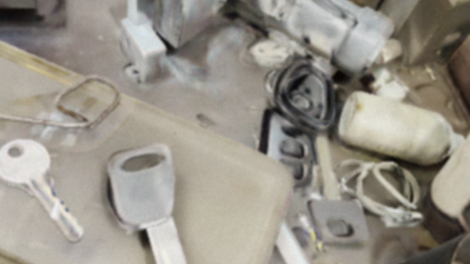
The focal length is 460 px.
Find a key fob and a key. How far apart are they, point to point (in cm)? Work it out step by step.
Key fob: at (270, 134), depth ≈ 26.9 cm
Key: at (144, 209), depth ≈ 17.2 cm
Gap in the image plane ≈ 7.1 cm
Depth gap = 26.9 - 17.2 = 9.7 cm
Total distance = sqrt(gap in the image plane^2 + depth gap^2) = sqrt(7.1^2 + 9.7^2) = 12.0 cm
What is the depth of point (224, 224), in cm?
19.9
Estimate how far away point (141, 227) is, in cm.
17.0
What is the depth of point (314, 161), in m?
0.27
